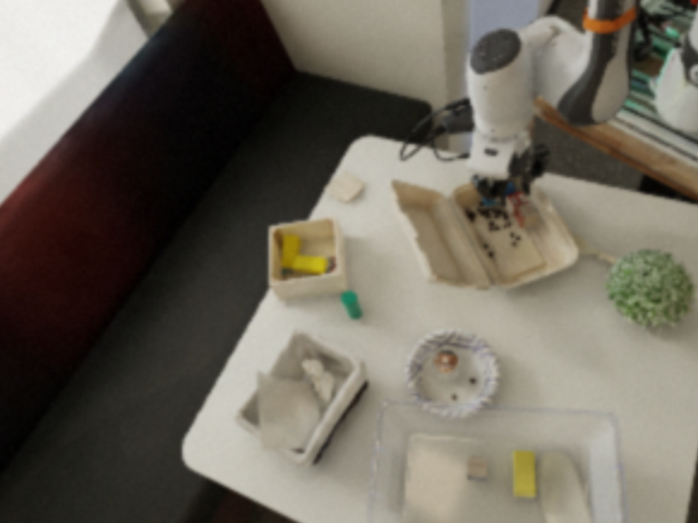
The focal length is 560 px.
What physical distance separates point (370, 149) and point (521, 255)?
41.2 cm

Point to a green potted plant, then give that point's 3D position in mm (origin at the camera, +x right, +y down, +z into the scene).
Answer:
(656, 284), at (454, 34, 812)

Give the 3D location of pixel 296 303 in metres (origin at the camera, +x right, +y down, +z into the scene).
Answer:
(-0.097, 0.080, 1.065)

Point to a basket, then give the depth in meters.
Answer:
[308, 341], 0.939 meters

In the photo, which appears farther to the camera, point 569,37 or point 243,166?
point 243,166

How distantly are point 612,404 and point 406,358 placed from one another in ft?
1.09

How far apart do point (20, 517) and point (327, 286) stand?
86.0cm

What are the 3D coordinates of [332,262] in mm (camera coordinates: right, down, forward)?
(-30, 3, 1087)

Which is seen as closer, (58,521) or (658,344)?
(658,344)

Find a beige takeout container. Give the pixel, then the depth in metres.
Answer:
(440,245), 0.989 metres

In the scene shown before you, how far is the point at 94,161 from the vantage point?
1.31 m

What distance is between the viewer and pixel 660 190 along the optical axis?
1175 mm

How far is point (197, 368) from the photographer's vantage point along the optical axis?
52.16 inches

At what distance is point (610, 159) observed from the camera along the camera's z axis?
1958 mm

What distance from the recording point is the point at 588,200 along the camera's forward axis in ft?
3.44

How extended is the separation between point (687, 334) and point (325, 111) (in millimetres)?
1149

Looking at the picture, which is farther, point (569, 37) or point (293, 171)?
point (293, 171)

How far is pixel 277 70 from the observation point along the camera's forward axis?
172.4 cm

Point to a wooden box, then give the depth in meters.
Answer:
(334, 281), 1.024 meters

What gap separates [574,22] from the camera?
2.34 m

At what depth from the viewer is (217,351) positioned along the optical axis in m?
1.34
